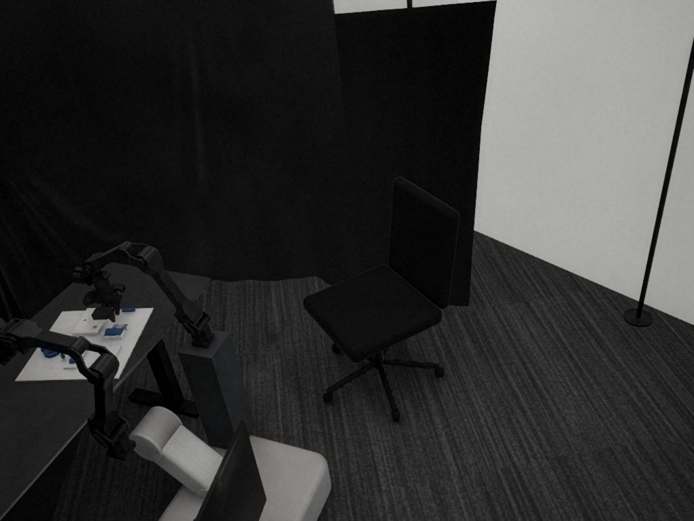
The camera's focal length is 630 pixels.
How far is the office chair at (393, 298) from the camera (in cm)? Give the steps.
Physical size ≈ 61.4 cm
Edge pixels: (316, 291), (448, 304)
Size in pixels = √((448 - 316)² + (304 - 291)²) = 133 px
Depth = focal length × physical size / size in pixels = 630 × 61.4 / 133 = 290.8 cm
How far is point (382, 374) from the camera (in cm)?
295.4
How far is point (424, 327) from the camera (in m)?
2.71
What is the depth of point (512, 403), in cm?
285.8
